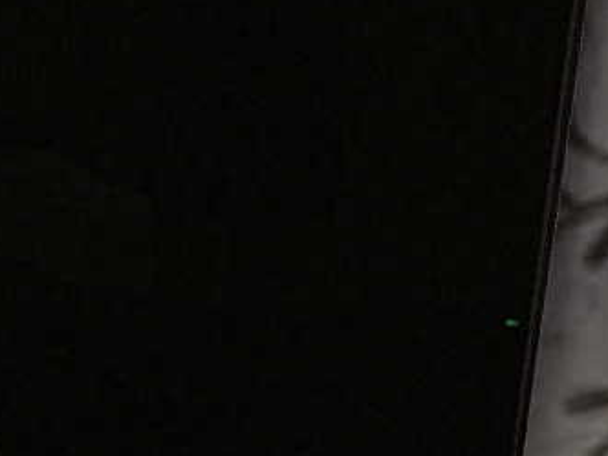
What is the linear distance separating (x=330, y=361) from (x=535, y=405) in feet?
0.103

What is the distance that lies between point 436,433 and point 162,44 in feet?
0.164

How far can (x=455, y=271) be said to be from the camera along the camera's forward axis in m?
0.082

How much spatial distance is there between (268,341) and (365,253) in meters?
0.014

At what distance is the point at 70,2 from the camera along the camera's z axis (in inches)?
2.91

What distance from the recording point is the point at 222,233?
79 millimetres

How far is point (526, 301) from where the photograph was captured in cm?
8.3

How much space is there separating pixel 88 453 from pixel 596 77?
0.071m

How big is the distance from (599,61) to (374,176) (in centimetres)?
3.2

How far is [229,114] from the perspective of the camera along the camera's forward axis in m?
0.077

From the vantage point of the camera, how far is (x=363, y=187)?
7.9cm

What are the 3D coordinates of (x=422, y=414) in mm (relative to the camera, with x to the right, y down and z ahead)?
(13, 20, 85)

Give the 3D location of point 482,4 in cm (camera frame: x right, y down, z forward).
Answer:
(1.7, -2.1, 7.6)

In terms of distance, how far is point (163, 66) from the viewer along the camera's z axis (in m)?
0.076

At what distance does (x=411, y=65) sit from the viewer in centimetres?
7.7

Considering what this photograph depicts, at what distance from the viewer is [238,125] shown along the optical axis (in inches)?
3.04

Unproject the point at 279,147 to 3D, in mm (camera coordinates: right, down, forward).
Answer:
(-3, -8, 78)

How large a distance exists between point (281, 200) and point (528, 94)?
0.026 meters
